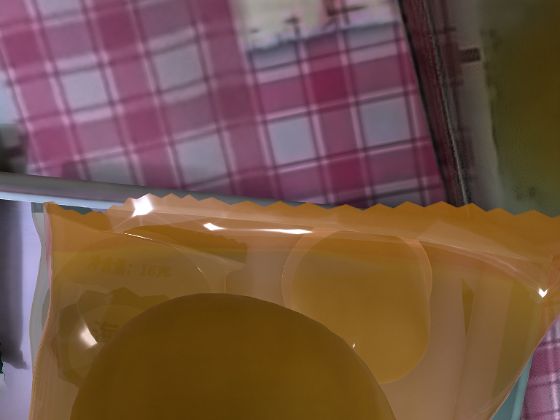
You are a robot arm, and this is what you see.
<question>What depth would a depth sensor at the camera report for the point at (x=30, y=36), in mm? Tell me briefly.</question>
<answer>It's about 180 mm away.</answer>
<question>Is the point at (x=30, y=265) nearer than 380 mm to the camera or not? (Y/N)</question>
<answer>Y</answer>
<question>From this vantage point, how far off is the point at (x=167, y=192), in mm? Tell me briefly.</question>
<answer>Looks like 185 mm.</answer>
